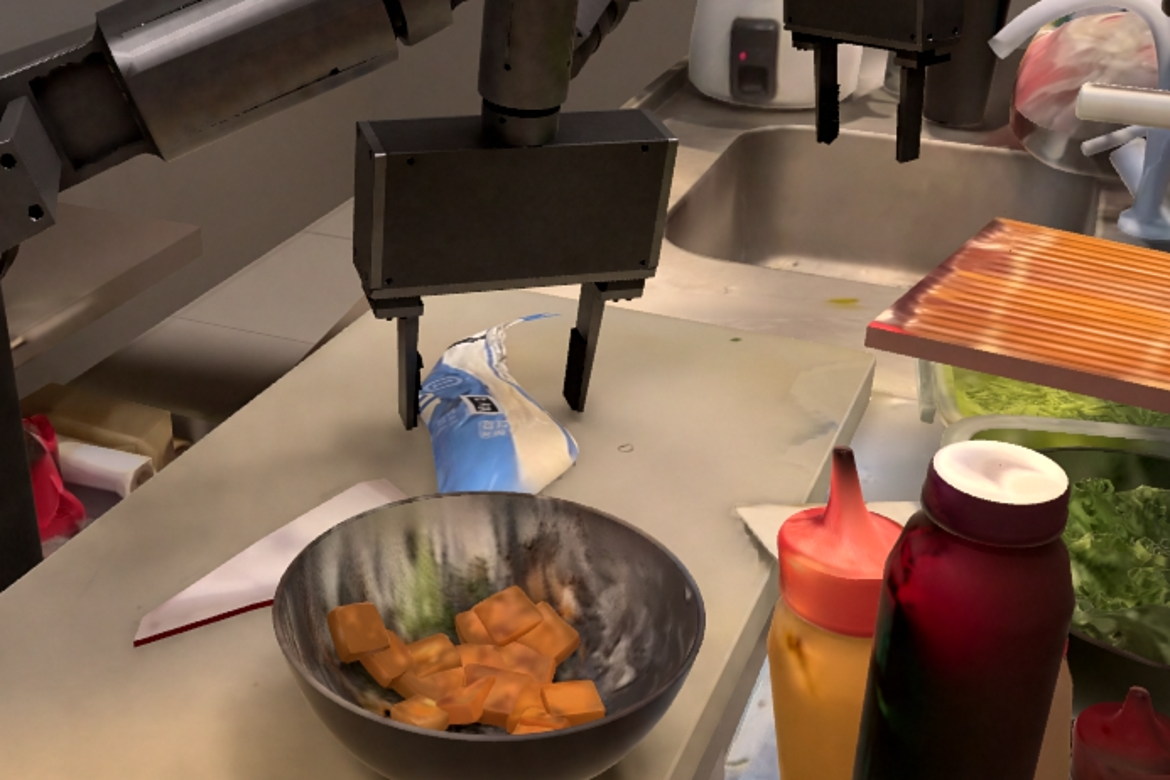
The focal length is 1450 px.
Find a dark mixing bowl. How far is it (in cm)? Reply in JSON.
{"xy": [620, 627], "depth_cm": 63.4}
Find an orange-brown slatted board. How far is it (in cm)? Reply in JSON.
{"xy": [993, 292], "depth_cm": 46.8}
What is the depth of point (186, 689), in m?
0.640
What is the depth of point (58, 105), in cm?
62.6
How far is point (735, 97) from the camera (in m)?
1.608
